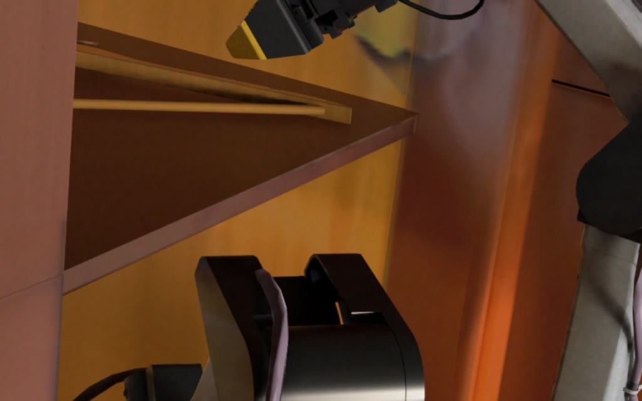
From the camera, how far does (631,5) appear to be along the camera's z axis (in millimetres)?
1116

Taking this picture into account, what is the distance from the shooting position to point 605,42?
3.659 feet

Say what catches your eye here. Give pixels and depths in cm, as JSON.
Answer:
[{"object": "brown wooden hanger", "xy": [320, 108], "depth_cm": 127.8}]

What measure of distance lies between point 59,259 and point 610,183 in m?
0.462

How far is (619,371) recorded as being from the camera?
3.858 feet

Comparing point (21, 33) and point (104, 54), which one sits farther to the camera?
point (104, 54)

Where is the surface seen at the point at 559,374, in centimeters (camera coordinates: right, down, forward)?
(19.0, 13.9, 120.2)

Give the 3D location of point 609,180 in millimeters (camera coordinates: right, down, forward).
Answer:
(213, -15, 1113)

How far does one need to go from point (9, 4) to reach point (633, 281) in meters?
0.586

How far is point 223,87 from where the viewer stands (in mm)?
1297

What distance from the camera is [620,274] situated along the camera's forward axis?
1145 mm

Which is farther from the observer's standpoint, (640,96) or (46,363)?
(640,96)

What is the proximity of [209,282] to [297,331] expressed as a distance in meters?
0.069

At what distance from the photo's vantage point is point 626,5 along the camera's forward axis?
3.655 feet

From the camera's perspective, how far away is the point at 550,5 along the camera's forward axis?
1136 millimetres

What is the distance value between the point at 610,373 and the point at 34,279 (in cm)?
53.5

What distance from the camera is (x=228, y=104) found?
4.121 ft

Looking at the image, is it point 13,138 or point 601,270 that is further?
point 601,270
